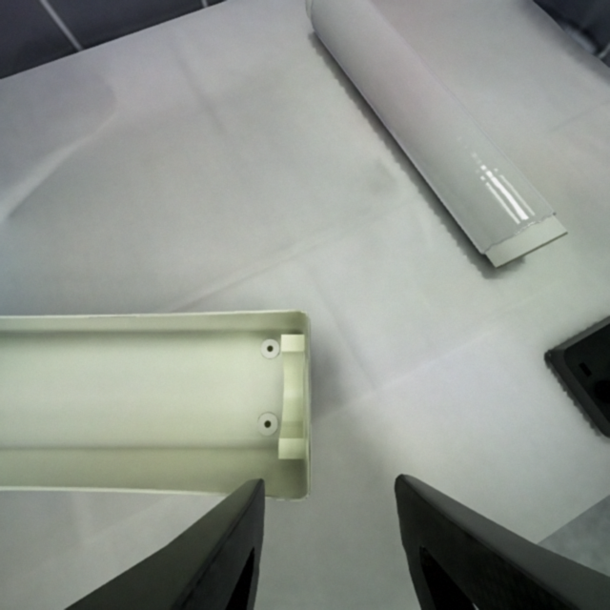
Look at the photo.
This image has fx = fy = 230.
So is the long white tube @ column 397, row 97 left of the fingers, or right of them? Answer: Right
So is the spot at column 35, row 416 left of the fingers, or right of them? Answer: Left
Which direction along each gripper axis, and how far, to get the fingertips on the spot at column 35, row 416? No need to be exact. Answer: Left 20 centimeters, then down 2 centimeters, then forward 10 centimeters
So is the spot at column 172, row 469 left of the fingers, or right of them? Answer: Left
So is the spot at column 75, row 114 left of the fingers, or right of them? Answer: Left
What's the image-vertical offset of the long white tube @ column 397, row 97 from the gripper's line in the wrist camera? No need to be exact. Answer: Up 23 centimeters
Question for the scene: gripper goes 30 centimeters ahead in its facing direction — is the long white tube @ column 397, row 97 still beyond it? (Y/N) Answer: N
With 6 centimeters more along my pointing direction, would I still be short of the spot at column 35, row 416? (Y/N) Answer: Y
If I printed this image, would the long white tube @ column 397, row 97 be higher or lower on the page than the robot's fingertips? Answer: Higher
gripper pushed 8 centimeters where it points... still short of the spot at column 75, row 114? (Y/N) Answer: Y
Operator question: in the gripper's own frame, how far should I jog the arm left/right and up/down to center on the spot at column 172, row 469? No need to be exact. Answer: Left 8 centimeters, then down 3 centimeters
